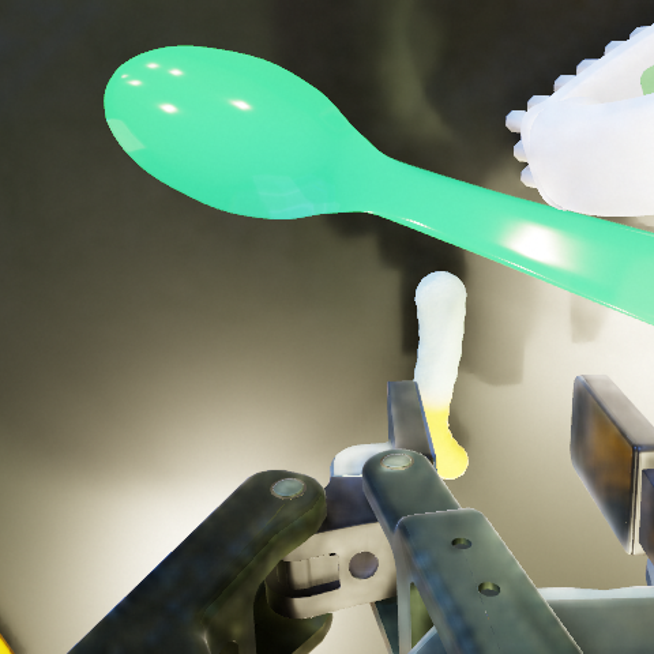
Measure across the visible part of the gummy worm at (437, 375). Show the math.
True span ≈ 1.0 cm
Edge pixels: (414, 375), (456, 375)
Span in the image = 456 − 414 = 42 px
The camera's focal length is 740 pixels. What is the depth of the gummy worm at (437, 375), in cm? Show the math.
Depth = focal length × true span / span in the image = 740 × 1.0 / 42 = 17.6 cm
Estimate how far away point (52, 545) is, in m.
0.203
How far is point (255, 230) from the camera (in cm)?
17.8
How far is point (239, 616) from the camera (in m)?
0.097
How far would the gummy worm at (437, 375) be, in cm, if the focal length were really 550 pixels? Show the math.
Depth = focal length × true span / span in the image = 550 × 1.0 / 42 = 13.1 cm
